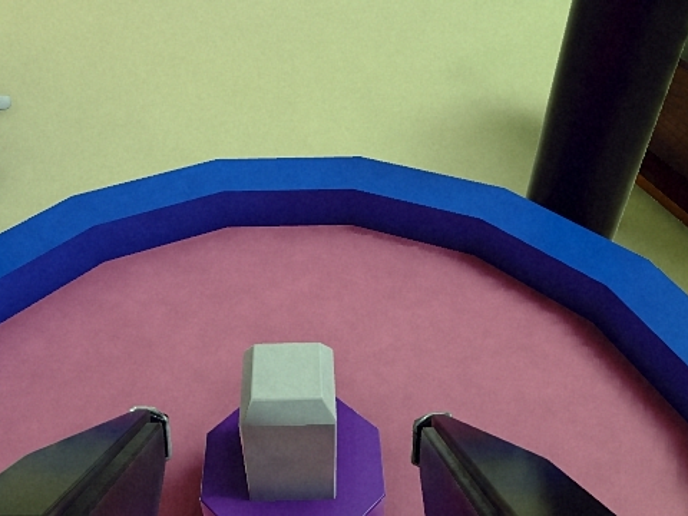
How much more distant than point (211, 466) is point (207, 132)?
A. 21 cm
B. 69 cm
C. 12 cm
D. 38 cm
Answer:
A.
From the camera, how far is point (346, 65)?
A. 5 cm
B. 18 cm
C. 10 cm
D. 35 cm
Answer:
D.
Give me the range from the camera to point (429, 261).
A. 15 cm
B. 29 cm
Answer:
A.
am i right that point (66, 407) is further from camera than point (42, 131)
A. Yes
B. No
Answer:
B.
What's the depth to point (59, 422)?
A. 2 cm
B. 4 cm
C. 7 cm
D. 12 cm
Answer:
D.
